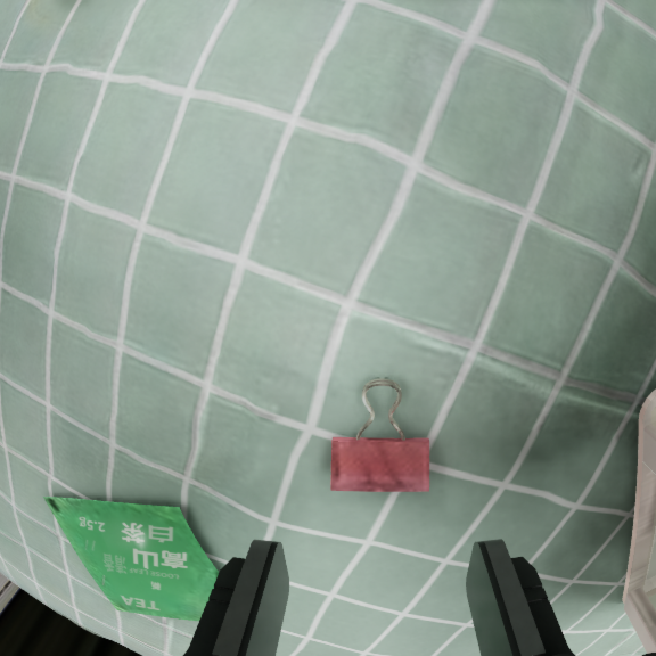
Expressed in the hand's own frame, the displacement to the green packet at pixel x=146, y=567 is 4.5 in left, 2.8 in down and 1.8 in forward.
To touch the point at x=121, y=600, the robot must shift its gripper 6.1 in left, 4.7 in down and 2.0 in forward.
To aim the arm at the point at x=376, y=380, jog it 0.0 in left and 1.3 in up.
Measured sideways from the fingers, the position of the point at x=60, y=514 is 6.7 in left.
The point at x=60, y=514 lies ahead of the gripper tips, along the gripper axis, by 2.0 in.
